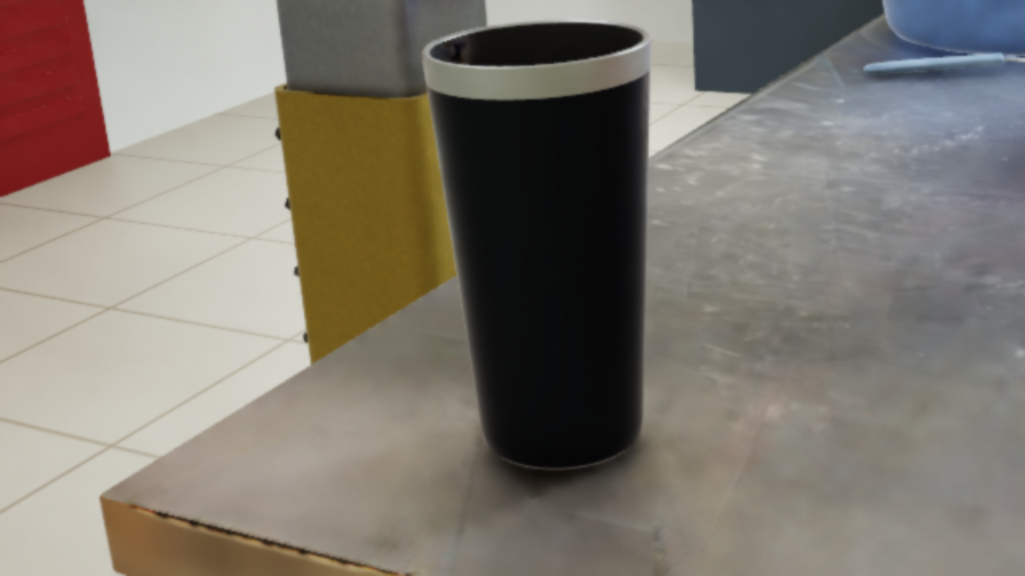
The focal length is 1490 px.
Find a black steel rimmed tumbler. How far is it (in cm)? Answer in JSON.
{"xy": [497, 125], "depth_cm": 55.0}
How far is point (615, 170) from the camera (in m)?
0.564
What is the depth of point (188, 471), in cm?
63.4
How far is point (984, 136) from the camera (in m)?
1.016
